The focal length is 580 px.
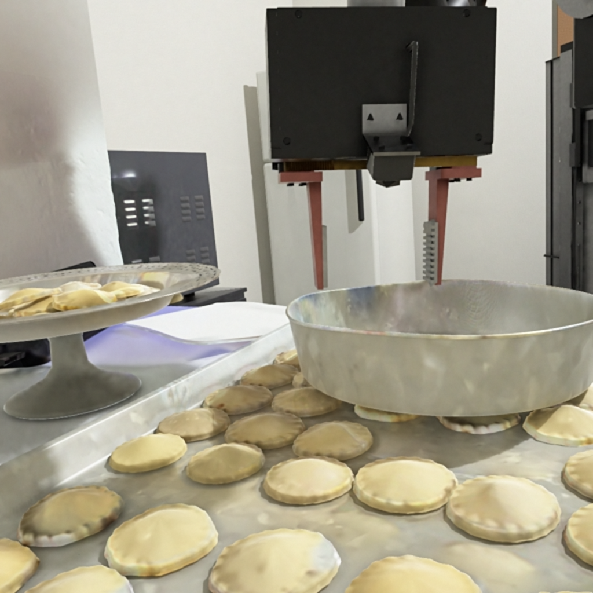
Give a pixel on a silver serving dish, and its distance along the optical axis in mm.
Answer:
(58, 397), 501 mm

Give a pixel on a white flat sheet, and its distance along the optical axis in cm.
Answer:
(223, 325), 75.9 cm

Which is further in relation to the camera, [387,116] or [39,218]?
[39,218]

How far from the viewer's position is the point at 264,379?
51.8cm

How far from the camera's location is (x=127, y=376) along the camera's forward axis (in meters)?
0.561

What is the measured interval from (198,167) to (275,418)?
122.1 centimetres

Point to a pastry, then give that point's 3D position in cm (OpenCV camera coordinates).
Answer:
(259, 395), at (-3.0, 8.1, 47.7)

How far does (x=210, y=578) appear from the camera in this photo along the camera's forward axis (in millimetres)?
261

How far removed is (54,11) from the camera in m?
1.034

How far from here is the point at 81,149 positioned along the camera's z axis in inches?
42.93

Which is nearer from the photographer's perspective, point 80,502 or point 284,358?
point 80,502

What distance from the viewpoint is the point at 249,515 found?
0.313 m

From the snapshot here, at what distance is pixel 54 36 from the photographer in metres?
1.035

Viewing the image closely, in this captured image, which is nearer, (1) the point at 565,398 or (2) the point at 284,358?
(1) the point at 565,398

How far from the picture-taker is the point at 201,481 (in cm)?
35.1

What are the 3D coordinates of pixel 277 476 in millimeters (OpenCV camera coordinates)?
(-11, 105, 339)

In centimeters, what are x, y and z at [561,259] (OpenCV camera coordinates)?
(51.8, -7.3, 113.8)

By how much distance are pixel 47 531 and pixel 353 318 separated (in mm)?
352

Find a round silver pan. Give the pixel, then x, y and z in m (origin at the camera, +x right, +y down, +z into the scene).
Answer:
(507,330), at (0.204, 0.033, 0.564)

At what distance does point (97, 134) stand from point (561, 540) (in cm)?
108.0

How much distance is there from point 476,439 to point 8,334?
33.9cm
